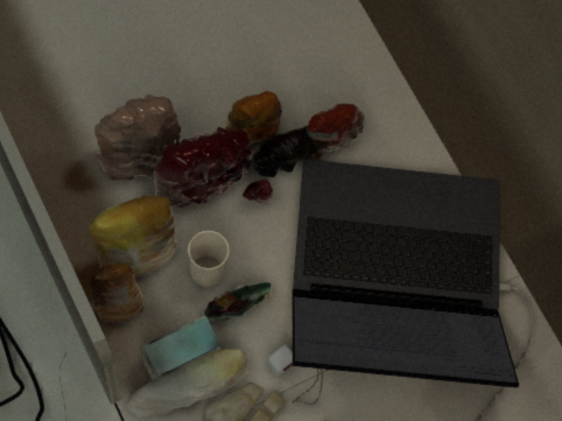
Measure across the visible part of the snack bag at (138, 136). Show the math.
True span: about 13.6 cm
Endpoints: (98, 143), (180, 130)
Span in pixels = sqrt((180 - 98)^2 + (143 - 130)^2) = 83 px
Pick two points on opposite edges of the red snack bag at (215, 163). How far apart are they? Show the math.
True span: about 16.6 cm
Endpoints: (155, 183), (251, 152)
Span in pixels = sqrt((251 - 155)^2 + (183 - 152)^2) = 101 px
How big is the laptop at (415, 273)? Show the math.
True span: about 34.9 cm
Endpoints: (295, 262), (499, 282)
Span in pixels = sqrt((499 - 295)^2 + (282 - 262)^2) = 205 px
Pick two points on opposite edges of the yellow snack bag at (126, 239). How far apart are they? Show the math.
True span: about 12.6 cm
Endpoints: (95, 249), (174, 226)
Span in pixels = sqrt((174 - 95)^2 + (249 - 226)^2) = 82 px
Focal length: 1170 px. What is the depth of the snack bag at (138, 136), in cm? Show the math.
Distance from the camera = focal length * true span / span in pixels = 1170 * 13.6 / 83 = 191.7 cm
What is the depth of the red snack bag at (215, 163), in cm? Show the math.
Distance from the camera = focal length * true span / span in pixels = 1170 * 16.6 / 101 = 192.3 cm
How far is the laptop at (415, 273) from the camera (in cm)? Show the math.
Distance from the camera = focal length * true span / span in pixels = 1170 * 34.9 / 205 = 199.2 cm
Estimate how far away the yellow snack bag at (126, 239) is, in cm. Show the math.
Distance from the camera = focal length * true span / span in pixels = 1170 * 12.6 / 82 = 179.8 cm
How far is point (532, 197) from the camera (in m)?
2.889
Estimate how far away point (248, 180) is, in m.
2.031
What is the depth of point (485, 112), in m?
2.961
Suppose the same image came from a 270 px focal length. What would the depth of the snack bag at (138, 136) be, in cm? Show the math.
Distance from the camera = focal length * true span / span in pixels = 270 * 13.6 / 83 = 44.2 cm
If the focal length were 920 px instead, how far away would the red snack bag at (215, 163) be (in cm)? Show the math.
Distance from the camera = focal length * true span / span in pixels = 920 * 16.6 / 101 = 151.2 cm
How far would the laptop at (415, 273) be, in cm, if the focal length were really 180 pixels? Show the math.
Distance from the camera = focal length * true span / span in pixels = 180 * 34.9 / 205 = 30.6 cm
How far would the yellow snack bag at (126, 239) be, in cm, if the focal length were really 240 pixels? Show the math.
Distance from the camera = focal length * true span / span in pixels = 240 * 12.6 / 82 = 36.9 cm
